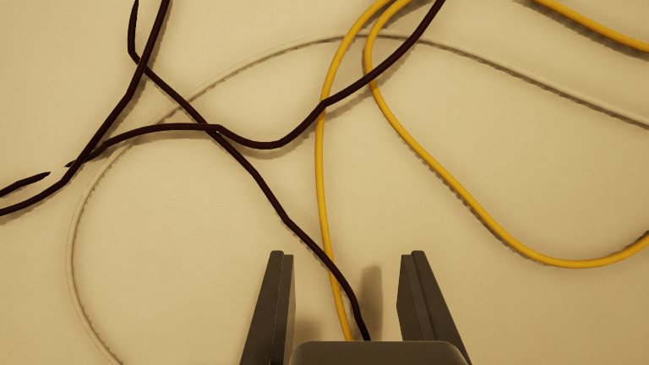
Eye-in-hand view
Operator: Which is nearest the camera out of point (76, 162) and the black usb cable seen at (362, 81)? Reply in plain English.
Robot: The closer one is the black usb cable seen at (362, 81).
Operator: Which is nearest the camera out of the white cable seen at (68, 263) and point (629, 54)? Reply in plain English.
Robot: The closer one is point (629, 54).
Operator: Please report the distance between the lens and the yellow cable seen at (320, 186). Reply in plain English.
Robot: The camera is 190 millimetres from the yellow cable seen at (320, 186).
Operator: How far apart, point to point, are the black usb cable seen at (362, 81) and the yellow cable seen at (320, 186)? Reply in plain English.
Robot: 47 millimetres or so.
